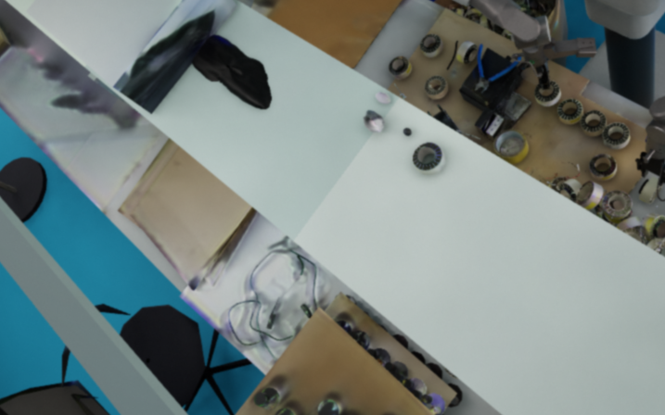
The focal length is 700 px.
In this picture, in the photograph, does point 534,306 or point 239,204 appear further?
point 239,204

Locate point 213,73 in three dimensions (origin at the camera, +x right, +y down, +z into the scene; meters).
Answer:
(-0.322, -0.364, 1.902)

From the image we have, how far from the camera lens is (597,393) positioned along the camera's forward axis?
128.7 centimetres

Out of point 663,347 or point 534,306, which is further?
point 534,306

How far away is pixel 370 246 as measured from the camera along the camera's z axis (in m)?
1.560

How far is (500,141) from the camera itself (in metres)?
2.007

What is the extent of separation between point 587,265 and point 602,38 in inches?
68.49

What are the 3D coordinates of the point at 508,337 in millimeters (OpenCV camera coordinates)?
(345, 255, 1380)

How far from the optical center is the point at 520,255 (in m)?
1.423

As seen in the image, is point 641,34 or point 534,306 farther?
point 641,34

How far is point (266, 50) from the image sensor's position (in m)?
1.864

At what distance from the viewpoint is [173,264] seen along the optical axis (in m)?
2.315

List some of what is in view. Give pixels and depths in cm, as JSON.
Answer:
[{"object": "stator", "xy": [647, 194], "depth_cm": 176.9}]

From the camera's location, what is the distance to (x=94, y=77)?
2.187 metres

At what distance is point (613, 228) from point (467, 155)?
339mm

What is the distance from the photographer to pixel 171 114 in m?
1.928

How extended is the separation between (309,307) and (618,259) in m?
0.995

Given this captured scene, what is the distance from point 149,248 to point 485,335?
1.381 m
